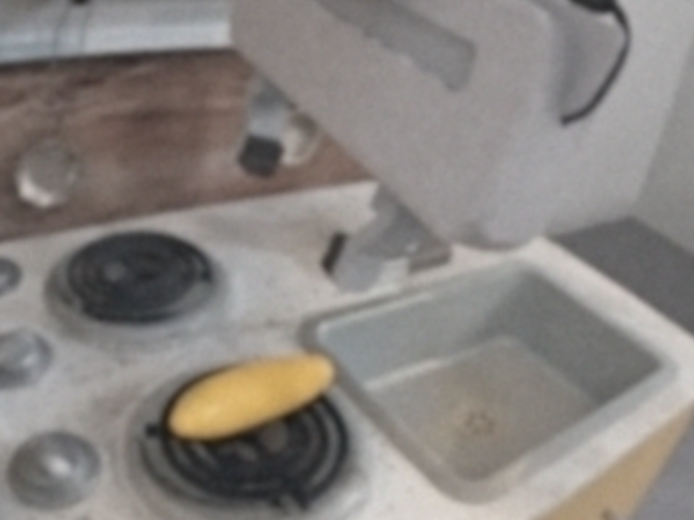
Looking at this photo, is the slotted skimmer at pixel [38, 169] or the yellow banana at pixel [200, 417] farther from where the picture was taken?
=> slotted skimmer
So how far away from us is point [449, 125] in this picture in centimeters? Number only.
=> 19.1
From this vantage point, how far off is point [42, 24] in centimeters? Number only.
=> 37.6
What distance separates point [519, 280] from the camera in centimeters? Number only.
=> 53.9
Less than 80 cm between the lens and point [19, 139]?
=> yes
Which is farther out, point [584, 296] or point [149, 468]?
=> point [584, 296]
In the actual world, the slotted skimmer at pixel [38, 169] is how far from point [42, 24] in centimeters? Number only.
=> 10.1
